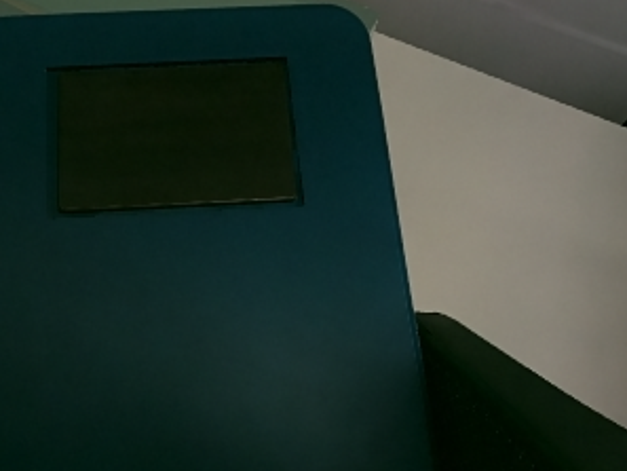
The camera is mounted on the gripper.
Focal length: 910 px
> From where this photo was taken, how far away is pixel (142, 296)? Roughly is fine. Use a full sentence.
From where the picture was taken, pixel (142, 296) is about 10 cm away.
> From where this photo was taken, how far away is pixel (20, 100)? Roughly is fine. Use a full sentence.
From where the picture was taken, pixel (20, 100) is about 11 cm away.
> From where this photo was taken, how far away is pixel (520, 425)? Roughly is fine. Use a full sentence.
From where the picture was taken, pixel (520, 425) is about 9 cm away.
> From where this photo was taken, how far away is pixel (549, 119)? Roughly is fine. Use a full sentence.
From where the picture was taken, pixel (549, 119) is about 30 cm away.
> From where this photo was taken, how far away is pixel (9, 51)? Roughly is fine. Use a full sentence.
From where the picture was taken, pixel (9, 51) is about 11 cm away.
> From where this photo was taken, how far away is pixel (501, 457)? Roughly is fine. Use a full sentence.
From where the picture was taken, pixel (501, 457) is about 9 cm away.
